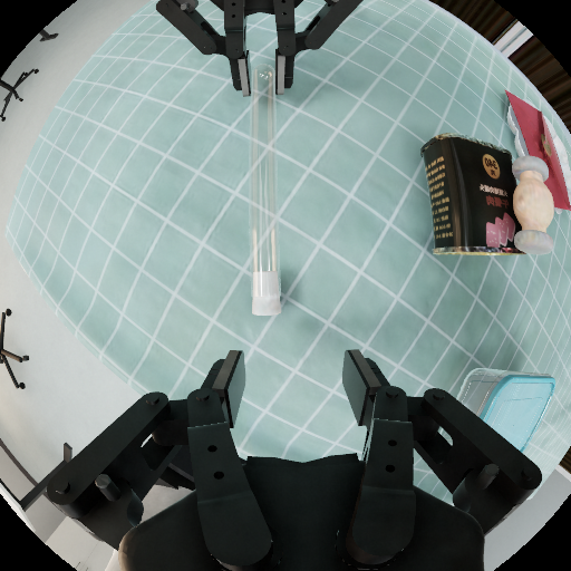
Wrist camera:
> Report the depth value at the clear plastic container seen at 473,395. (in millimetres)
164
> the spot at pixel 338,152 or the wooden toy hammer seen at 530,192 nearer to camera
wooden toy hammer seen at 530,192
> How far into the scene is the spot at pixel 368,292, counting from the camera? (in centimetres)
19
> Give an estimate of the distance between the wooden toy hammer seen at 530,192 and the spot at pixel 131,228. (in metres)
0.32
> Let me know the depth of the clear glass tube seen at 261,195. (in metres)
0.15
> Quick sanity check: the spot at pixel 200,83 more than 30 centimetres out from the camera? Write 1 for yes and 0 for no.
0
